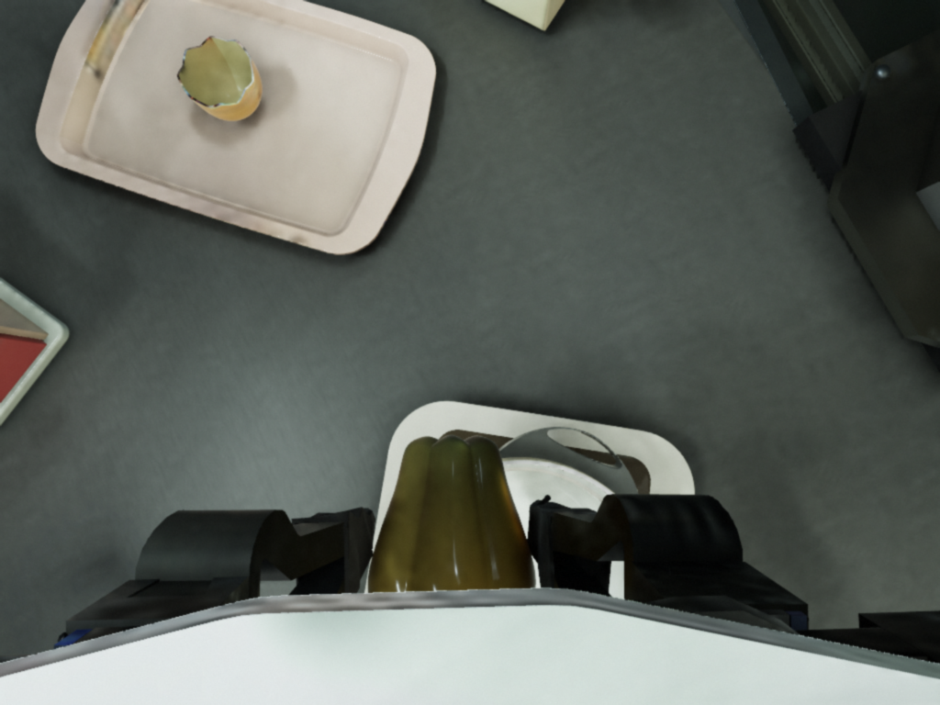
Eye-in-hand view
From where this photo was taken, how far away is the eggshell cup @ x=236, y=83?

30.9 cm

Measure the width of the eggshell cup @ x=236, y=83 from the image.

4.3 cm

